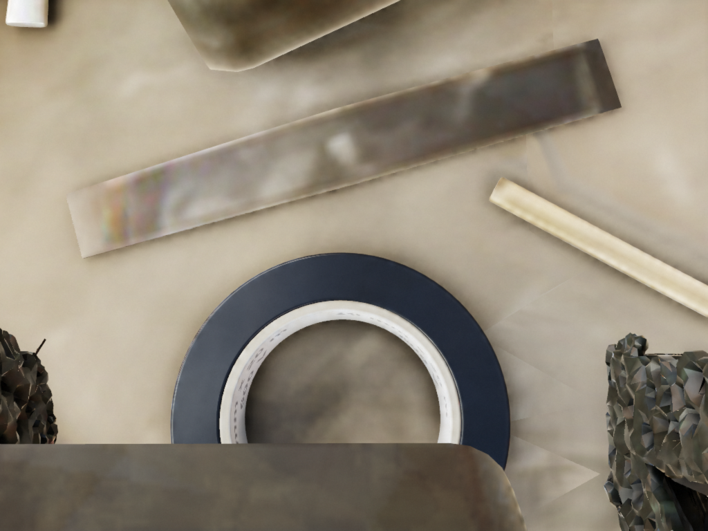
<question>Which of point [204, 389] and the flat strip @ [247, 188] is at the greater distance from the camera?</question>
<answer>It would be the flat strip @ [247, 188].</answer>
<question>what depth is the wooden stick @ [545, 210] at
Measure in centimetres.</question>
<answer>The wooden stick @ [545, 210] sits about 16.1 cm away.</answer>
<question>am i right that point [10, 386] is further from camera than point [25, 2]</question>
<answer>no</answer>
<question>Point [648, 368] is how far from the camera, in centimetres?</question>
<answer>9.6 cm, roughly.</answer>
<question>Which of point [505, 496] and point [50, 260] is the camera farther from?</question>
<answer>Point [50, 260] is further.</answer>
<question>How far is point [10, 386] to point [685, 182], in centimetres?</question>
<answer>About 12.7 cm apart.</answer>
<question>How far is point [685, 182] from me, looking through this camera, in centimetres?</question>
<answer>It's about 16.5 cm away.</answer>
<question>Not the pixel distance, the real one: how far is the wooden stick @ [545, 210] from the flat strip @ [247, 188], in centimetres?</question>
<answer>Roughly 5.7 cm.</answer>
